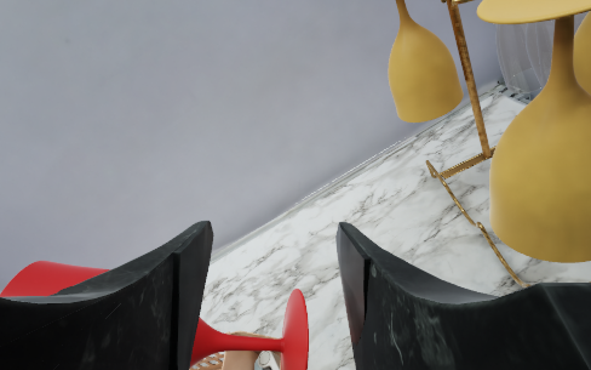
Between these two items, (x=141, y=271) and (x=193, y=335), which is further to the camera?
(x=193, y=335)

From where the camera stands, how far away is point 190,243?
116mm

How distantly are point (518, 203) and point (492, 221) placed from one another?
4.8 cm

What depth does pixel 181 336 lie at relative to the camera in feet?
0.357

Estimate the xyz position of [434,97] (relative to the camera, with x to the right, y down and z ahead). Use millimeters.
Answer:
(167, -105, 401)

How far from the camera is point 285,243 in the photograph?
2.243ft

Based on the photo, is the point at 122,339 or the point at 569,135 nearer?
the point at 122,339

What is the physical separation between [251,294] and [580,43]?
1.907ft

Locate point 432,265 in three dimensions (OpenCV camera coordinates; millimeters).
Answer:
(199, 117, 477)

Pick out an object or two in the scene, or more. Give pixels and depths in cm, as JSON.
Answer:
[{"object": "red wine glass", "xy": [212, 345], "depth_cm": 20.7}, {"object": "yellow wine glass", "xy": [549, 177], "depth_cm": 19.8}]

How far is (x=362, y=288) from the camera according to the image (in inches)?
4.04

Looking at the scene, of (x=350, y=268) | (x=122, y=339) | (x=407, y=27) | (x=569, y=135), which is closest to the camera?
(x=122, y=339)

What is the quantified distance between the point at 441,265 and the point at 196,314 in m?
0.427

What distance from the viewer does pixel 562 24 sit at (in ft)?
0.559

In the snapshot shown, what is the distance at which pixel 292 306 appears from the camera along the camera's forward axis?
23.3cm

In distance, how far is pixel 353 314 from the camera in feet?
0.385

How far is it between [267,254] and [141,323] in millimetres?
616

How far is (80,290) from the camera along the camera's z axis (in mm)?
74
